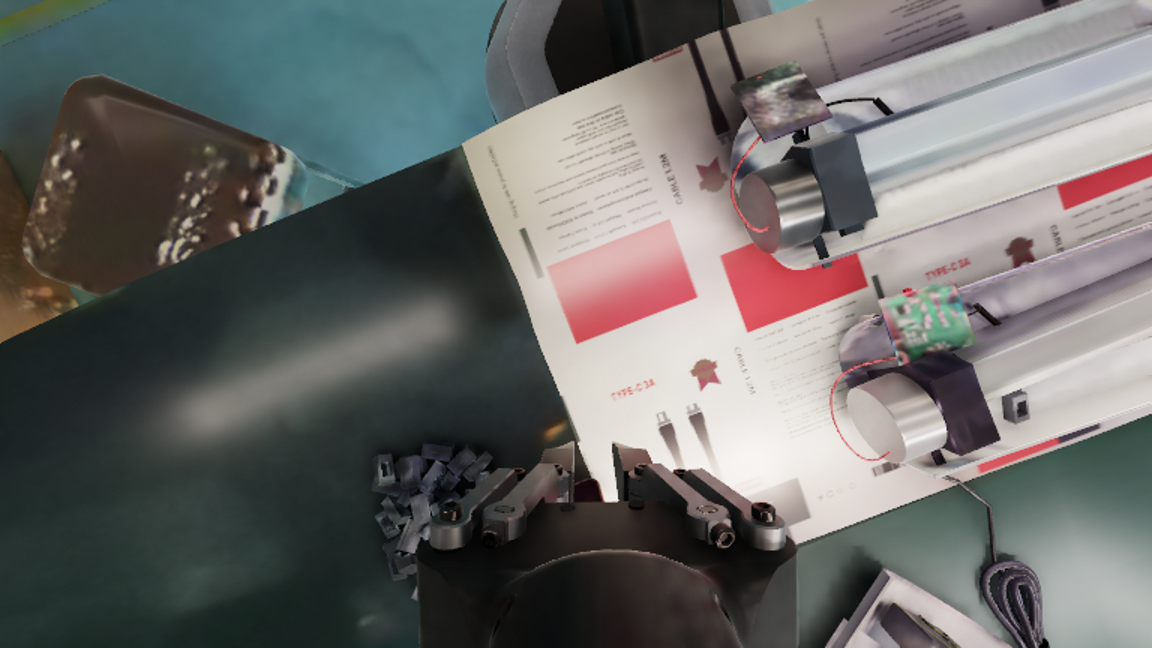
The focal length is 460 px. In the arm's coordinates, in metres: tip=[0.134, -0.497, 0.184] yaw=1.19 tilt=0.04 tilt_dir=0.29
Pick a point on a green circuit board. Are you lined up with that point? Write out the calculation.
Green circuit board: at (920, 335)
Where the gripper would land: (585, 402)
Error right in the image: about 0.201 m
Error up in the image: about 0.050 m
Image right, in the arm's axes = (cos(yaw), sin(yaw)) = (cos(1.19), sin(1.19)) = (0.372, 0.928)
Image up, in the arm's axes = (-sin(yaw), cos(yaw)) = (-0.928, 0.372)
Move = error right * image right + error up * image up = 0.201 * (0.372, 0.928) + 0.050 * (-0.928, 0.372) = (0.028, 0.205) m
Goal = tip + move = (0.134, -0.497) + (0.028, 0.205) = (0.162, -0.292) m
Distance to move = sqrt(0.028^2 + 0.205^2) = 0.207 m
Lined up (within 0.02 m)? 0.207 >= 0.02, so no
